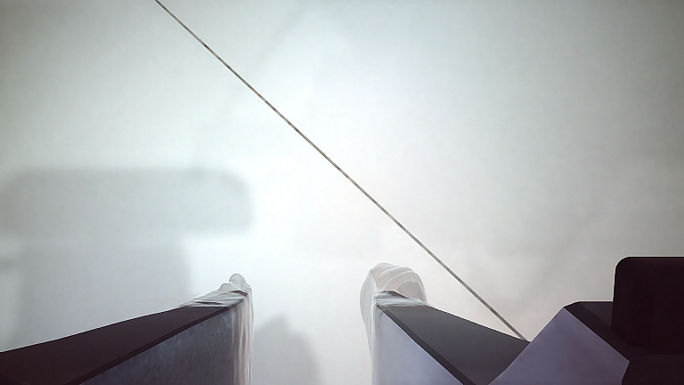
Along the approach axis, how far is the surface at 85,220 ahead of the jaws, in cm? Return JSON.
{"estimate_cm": 8.6}

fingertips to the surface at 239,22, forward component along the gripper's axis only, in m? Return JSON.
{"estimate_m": 0.126}

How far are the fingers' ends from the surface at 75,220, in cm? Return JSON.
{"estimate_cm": 12.3}

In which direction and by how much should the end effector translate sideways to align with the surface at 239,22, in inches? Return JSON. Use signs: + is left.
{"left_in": 1.4}

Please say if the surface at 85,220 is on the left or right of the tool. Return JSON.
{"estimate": "left"}

